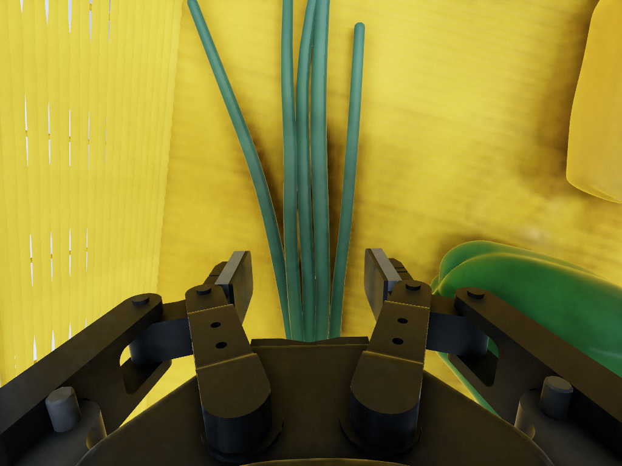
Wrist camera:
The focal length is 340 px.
* **the surface at <254, 347> / the green onion near <293, 317> distance:** 0.087 meters
* **3D dist the surface at <330, 255> to the surface at <613, 11>:** 0.139 meters
* **depth order the surface at <613, 11> vs the surface at <475, 199> - farther:** the surface at <475, 199>
* **camera range to the surface at <146, 27>:** 0.135 meters
* **estimated depth of the green onion near <293, 317>:** 0.173 meters
* **the surface at <211, 145> depth estimate:** 0.162 meters
* **Euclidean distance the surface at <211, 145> to the surface at <146, 27>:** 0.051 meters
